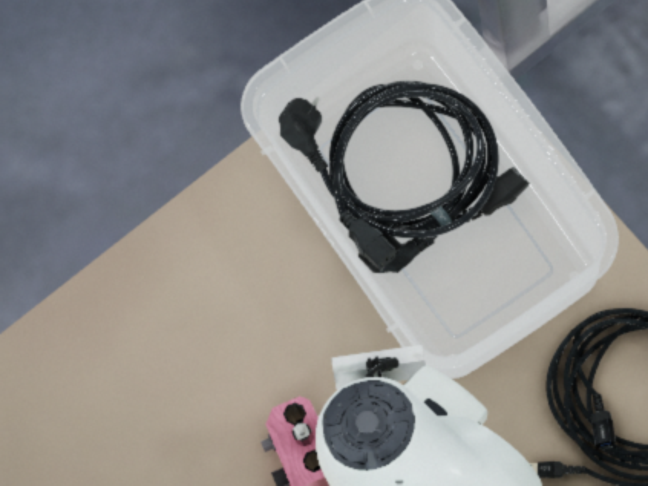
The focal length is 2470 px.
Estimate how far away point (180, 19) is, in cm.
329.8
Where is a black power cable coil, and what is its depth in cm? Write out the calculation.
Pixel: (296, 123)
Opposite edges: (331, 193), (471, 99)
Span in the image = √((471 - 331)² + (193 - 99)²) = 169 px
True span ≈ 16.0 cm
Depth = focal length · true span / span in the image = 2470 · 16.0 / 169 = 233.8 cm
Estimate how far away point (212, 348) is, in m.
2.247
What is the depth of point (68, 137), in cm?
326.3
